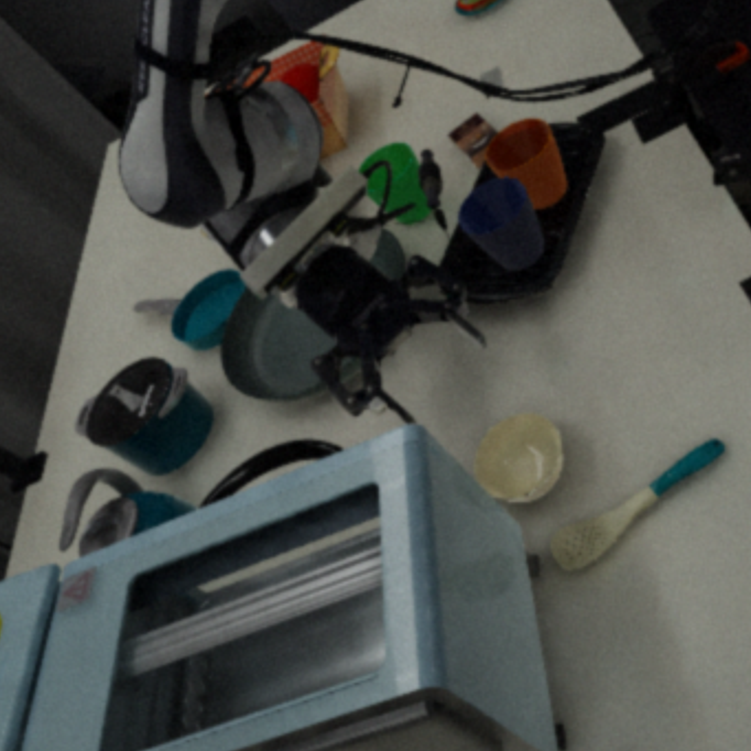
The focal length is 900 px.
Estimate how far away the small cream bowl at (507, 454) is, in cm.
76.7
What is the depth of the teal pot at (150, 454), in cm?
95.4
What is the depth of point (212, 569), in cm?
65.8
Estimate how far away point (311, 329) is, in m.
1.057
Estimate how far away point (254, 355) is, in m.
1.072
